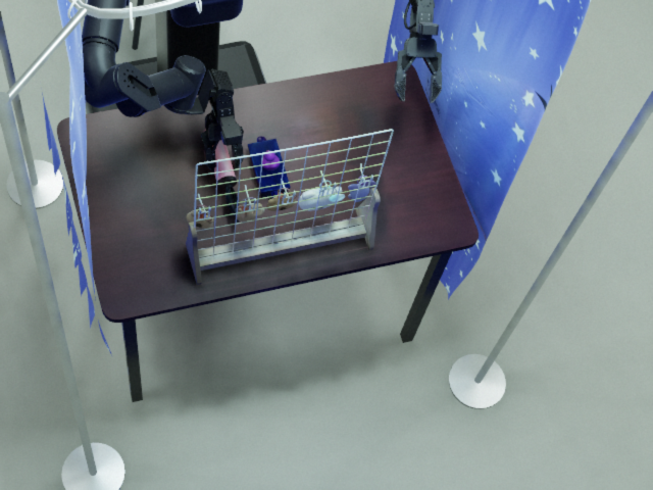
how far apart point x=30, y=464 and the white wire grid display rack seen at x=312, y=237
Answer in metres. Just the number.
1.14
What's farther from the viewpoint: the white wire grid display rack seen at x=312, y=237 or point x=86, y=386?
point x=86, y=386
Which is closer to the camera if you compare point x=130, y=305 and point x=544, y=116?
point x=130, y=305
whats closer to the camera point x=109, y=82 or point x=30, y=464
point x=109, y=82
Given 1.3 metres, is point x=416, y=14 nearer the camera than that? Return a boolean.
False
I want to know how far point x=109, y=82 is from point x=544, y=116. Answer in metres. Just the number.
2.05
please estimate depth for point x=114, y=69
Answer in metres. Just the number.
2.53
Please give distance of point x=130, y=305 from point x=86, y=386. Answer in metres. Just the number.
0.76
